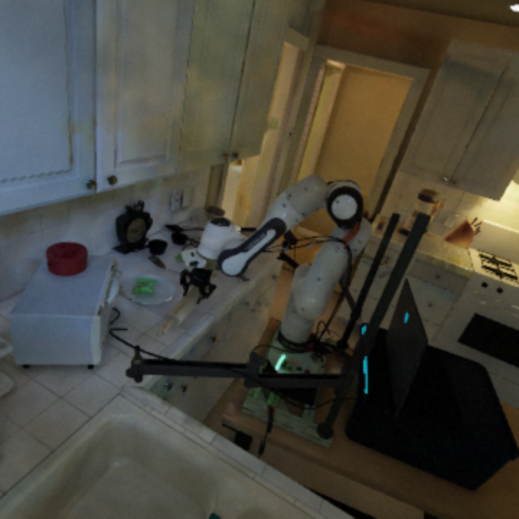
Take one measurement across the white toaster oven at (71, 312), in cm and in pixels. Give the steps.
True size ~ 31.0 cm
Edges: (10, 312), (112, 312)
Size in pixels = 112 - 10 = 102 px
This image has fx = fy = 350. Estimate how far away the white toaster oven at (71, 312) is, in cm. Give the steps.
Depth = focal length * true size / size in pixels = 350 * 31.0 / 102 = 106.4 cm
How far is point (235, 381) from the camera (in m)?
2.33
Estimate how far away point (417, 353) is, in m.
0.90
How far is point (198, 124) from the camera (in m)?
1.36
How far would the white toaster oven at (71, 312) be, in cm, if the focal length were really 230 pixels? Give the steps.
Depth = focal length * true size / size in pixels = 230 * 31.0 / 102 = 69.9 cm
